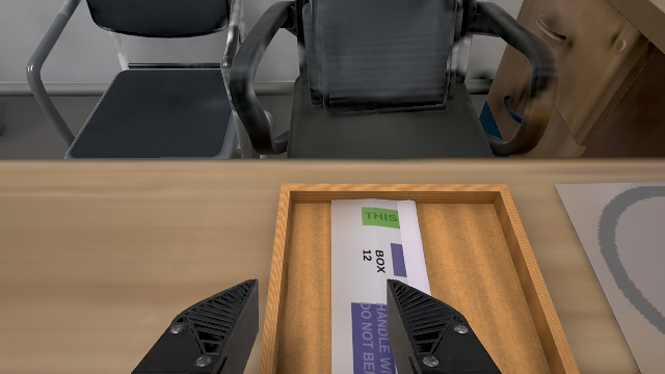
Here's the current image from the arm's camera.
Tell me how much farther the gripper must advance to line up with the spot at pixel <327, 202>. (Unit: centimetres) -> Around 14.3 centimetres
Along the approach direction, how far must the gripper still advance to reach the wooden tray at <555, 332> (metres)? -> Around 0.044 metres
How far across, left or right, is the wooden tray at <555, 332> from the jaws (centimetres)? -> Right 14.0 centimetres
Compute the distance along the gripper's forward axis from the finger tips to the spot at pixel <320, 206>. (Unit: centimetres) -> Around 14.2 centimetres
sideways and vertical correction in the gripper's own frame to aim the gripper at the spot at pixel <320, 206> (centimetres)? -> Left 1.1 centimetres, then up 1.6 centimetres
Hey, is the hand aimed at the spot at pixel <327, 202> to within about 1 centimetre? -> No
